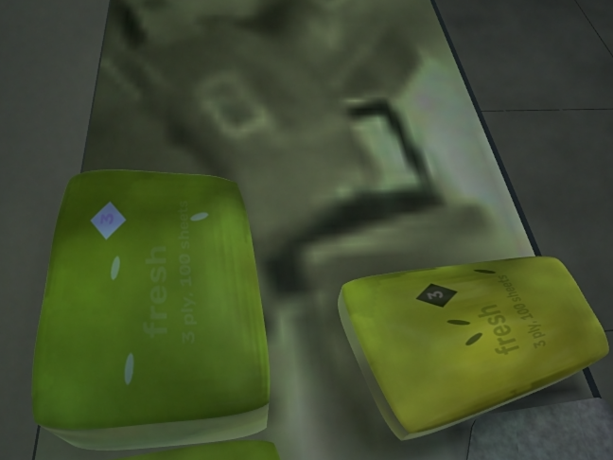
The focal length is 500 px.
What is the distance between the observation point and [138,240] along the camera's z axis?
0.216m

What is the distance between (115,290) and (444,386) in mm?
147

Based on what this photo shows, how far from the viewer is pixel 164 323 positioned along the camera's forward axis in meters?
0.197

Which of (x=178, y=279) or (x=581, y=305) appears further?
(x=581, y=305)

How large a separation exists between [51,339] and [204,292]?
5.9 cm

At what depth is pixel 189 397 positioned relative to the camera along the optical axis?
187mm

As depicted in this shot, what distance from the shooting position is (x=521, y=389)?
0.231 m

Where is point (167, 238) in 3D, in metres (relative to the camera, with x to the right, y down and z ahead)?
(-0.060, 0.003, 0.217)

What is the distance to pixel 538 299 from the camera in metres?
0.253

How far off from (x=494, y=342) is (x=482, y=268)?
0.135ft

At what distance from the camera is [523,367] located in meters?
0.234

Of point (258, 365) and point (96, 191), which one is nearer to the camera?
point (258, 365)

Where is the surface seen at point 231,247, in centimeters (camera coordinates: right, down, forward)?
(-3.3, 0.8, 22.0)

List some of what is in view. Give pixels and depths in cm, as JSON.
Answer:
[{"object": "yellow green tissue pack", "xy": [444, 323], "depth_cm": 24.0}]

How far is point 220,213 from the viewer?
0.748ft

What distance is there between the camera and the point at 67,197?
0.754 feet

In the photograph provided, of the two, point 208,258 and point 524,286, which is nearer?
point 208,258
